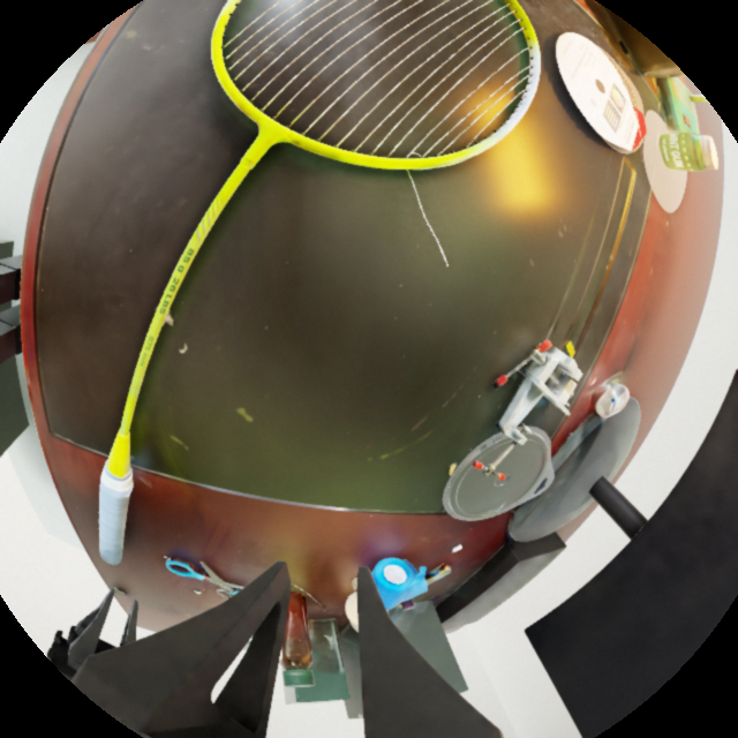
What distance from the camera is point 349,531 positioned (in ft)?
0.864

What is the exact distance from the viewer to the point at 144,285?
0.138 meters

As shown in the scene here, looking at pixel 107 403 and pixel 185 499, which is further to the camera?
pixel 185 499

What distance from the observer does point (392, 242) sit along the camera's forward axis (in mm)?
163

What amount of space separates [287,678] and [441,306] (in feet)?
1.326

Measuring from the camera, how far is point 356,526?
10.31 inches

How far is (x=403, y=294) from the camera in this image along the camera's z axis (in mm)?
178

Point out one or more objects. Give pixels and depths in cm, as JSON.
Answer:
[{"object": "thin flat disc", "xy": [602, 129], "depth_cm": 13.6}, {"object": "clamp", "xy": [562, 389], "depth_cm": 21.3}, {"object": "blue handled scissors", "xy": [182, 563], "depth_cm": 23.5}]

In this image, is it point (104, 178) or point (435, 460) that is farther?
point (435, 460)

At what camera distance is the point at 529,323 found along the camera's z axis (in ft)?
0.681

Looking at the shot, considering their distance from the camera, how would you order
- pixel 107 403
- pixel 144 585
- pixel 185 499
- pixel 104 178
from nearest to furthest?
pixel 104 178 < pixel 107 403 < pixel 185 499 < pixel 144 585

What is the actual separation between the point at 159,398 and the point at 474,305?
0.738 ft

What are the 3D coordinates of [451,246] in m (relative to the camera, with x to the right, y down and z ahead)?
(0.051, -0.077, 0.171)

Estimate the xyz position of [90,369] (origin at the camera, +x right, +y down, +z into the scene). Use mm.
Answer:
(-198, 0, 146)

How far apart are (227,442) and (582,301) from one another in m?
0.315

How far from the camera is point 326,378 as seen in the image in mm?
190

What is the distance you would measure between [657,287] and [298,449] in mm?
437

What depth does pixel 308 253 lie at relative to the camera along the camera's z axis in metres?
0.155
